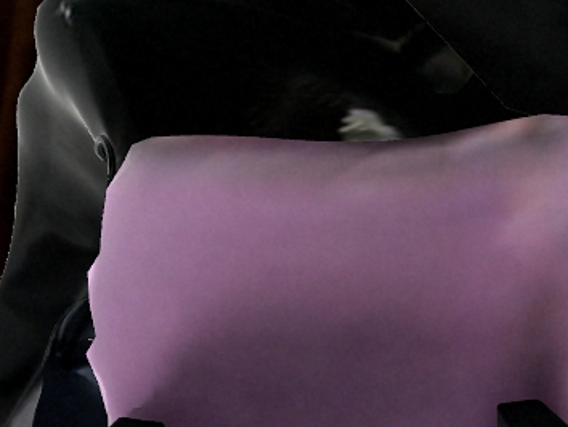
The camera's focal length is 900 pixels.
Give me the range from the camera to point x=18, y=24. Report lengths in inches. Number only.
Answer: 38.7
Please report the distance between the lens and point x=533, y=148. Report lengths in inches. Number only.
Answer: 3.9
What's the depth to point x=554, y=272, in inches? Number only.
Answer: 3.9
